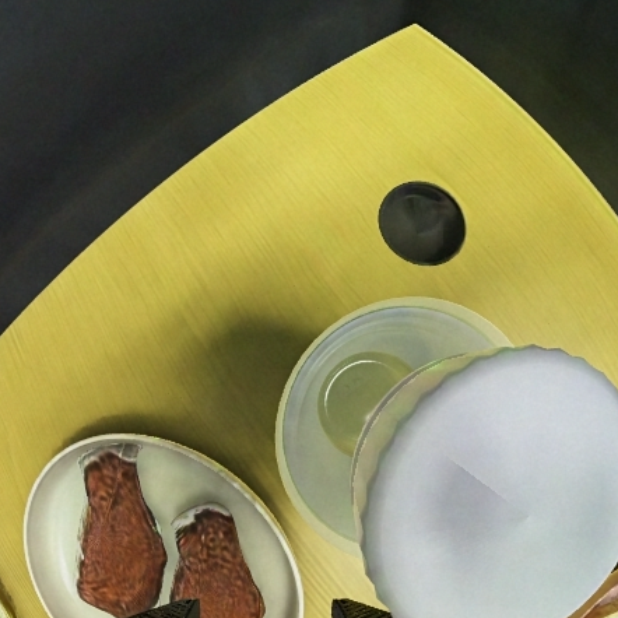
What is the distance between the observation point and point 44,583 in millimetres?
200

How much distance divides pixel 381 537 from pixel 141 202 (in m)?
0.300

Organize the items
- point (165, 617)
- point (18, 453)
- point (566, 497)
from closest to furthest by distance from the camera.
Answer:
point (566, 497) → point (165, 617) → point (18, 453)

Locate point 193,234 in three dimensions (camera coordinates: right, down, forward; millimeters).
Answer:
(-81, -54, 267)

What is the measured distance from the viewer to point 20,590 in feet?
0.730

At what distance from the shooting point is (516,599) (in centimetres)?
2.6

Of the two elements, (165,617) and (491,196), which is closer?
(165,617)

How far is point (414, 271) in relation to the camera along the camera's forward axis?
0.818 feet

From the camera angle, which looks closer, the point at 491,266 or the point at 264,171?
the point at 491,266

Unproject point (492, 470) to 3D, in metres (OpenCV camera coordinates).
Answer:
(0.016, 0.013, 0.029)

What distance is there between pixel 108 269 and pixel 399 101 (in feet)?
0.848

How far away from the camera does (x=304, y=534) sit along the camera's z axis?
0.732ft

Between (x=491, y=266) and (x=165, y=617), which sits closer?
(x=165, y=617)

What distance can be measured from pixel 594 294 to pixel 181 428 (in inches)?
12.06

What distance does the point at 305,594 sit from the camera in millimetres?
214

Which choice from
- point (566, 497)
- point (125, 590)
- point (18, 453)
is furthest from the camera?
point (18, 453)

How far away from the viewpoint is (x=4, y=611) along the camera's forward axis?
0.200 meters

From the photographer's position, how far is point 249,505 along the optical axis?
0.221 m

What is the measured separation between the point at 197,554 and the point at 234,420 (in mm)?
90

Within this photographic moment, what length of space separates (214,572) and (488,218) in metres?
0.294

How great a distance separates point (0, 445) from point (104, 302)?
0.166 metres

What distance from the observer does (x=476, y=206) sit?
255 millimetres

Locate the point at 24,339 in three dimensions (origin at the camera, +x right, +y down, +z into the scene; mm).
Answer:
(-234, 23, 265)
